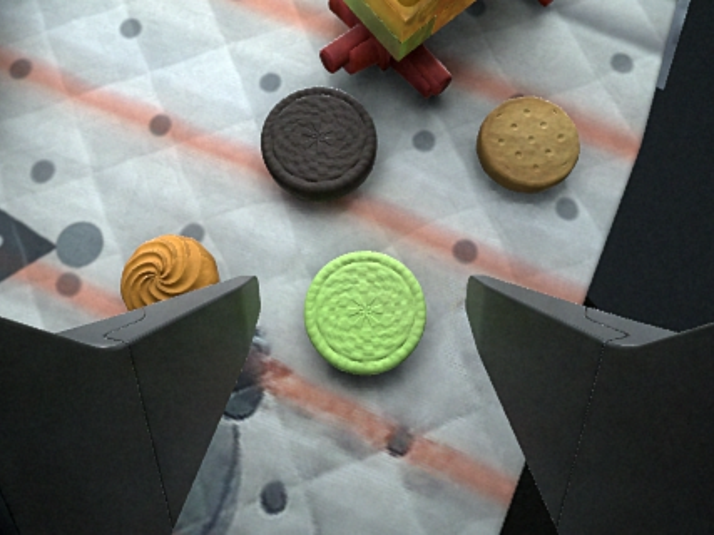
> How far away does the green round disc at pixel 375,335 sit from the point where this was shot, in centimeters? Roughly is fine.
12 centimeters
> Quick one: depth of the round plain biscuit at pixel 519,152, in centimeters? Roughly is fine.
14 centimeters
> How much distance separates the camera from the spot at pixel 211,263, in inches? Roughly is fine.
5 inches
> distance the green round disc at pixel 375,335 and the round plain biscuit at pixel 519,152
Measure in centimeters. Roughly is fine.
8 centimeters
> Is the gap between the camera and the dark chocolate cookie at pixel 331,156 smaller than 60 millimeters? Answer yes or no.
no
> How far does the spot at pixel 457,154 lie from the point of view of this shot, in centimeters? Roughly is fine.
15 centimeters
